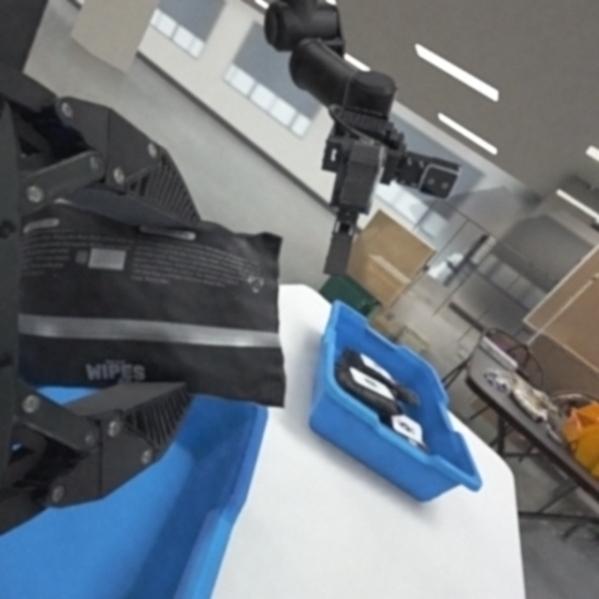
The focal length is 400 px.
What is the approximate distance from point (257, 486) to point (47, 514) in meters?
0.178

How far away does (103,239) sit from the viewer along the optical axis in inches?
6.70

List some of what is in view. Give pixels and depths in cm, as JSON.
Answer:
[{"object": "side table", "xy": [540, 436], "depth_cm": 119.9}]

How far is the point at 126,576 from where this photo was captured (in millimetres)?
254

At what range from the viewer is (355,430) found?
48.0cm

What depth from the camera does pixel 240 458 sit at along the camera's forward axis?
0.291m

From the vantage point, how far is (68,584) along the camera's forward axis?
0.765 ft

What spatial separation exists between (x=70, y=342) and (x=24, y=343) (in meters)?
0.023

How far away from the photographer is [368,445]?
1.593 feet

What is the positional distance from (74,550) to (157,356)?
0.571 feet

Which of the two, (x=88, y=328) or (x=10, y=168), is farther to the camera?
(x=88, y=328)

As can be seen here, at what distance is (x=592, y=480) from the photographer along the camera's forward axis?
1165 millimetres

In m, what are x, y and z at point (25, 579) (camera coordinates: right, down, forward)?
(-0.152, 0.156, 0.223)

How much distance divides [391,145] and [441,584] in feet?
1.701

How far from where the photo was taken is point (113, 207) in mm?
145

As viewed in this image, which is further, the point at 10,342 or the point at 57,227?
the point at 57,227

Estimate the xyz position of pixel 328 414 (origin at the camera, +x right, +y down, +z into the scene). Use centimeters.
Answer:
(3.5, 13.7, 47.8)

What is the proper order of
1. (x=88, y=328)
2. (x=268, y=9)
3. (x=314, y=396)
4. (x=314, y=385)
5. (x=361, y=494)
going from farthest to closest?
(x=268, y=9), (x=314, y=385), (x=314, y=396), (x=361, y=494), (x=88, y=328)
